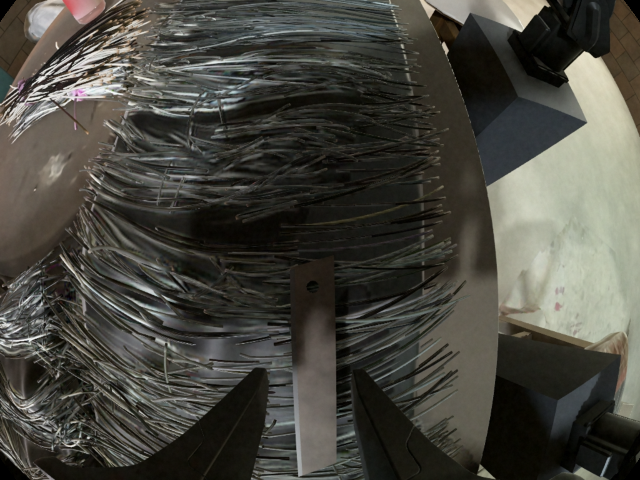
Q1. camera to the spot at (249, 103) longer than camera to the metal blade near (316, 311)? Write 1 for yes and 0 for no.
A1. 1

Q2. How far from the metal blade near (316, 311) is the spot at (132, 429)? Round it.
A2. about 15 centimeters

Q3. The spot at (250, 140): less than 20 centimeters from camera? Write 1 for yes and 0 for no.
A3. 1

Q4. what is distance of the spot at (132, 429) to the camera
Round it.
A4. about 11 centimeters

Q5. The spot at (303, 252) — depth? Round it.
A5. about 13 centimeters

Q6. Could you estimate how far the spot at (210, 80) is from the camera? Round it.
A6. about 14 centimeters

